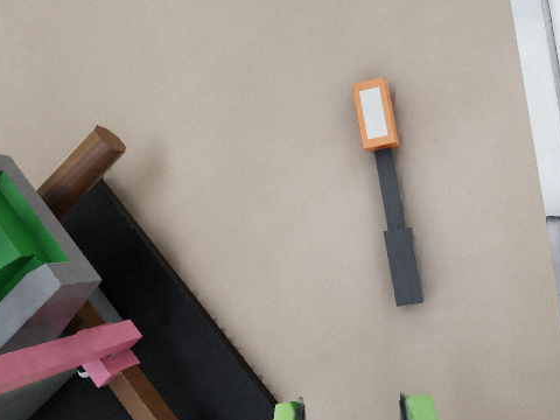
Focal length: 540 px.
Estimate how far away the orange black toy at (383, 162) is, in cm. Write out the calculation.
True span: about 10.1 cm
Edges: (369, 80), (409, 304)
Span in pixels = sqrt((409 - 369)^2 + (304 - 80)^2) = 228 px
Distance = focal length * true span / span in pixels = 540 * 10.1 / 228 = 23.9 cm
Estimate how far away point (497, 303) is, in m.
0.240
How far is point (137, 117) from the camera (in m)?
0.288
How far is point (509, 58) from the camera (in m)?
0.244
